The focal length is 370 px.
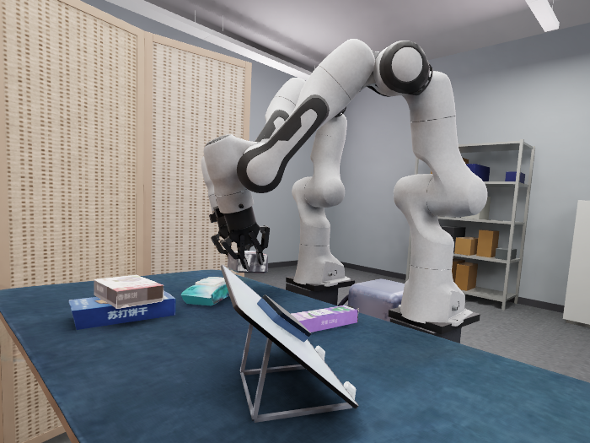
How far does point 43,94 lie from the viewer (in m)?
1.446

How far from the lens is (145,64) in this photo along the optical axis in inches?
68.65

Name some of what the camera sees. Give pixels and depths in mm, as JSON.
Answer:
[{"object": "white rectangular panel", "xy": [243, 306], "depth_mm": 469}, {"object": "blue cookie box", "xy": [97, 316], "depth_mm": 866}, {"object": "teal wet wipes pack", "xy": [204, 296], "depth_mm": 1039}, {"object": "black rectangular block", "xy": [283, 318], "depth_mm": 559}, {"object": "easel", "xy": [319, 409], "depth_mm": 521}, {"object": "purple long box", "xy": [319, 316], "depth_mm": 873}]

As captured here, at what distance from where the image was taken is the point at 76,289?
3.889 ft

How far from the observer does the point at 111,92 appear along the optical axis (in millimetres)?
1639

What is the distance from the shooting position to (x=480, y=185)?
0.846m

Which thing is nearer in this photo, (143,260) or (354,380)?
(354,380)

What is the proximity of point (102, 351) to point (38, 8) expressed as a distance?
1.301 m

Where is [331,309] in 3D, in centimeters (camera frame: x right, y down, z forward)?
(9.8, 22.7, 93.2)

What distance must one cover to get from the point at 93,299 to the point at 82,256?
2.456 ft

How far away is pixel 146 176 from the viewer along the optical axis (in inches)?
69.76

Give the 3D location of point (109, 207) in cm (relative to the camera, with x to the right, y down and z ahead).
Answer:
(-76.5, -5.5, 165.6)

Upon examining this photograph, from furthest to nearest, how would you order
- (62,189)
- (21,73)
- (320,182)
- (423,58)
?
(62,189), (21,73), (320,182), (423,58)

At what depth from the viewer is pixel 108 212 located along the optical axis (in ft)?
5.417

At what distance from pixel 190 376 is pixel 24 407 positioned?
1220mm

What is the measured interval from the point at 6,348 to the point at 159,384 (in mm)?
1118

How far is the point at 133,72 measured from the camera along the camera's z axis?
1.709 m

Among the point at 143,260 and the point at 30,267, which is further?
the point at 143,260
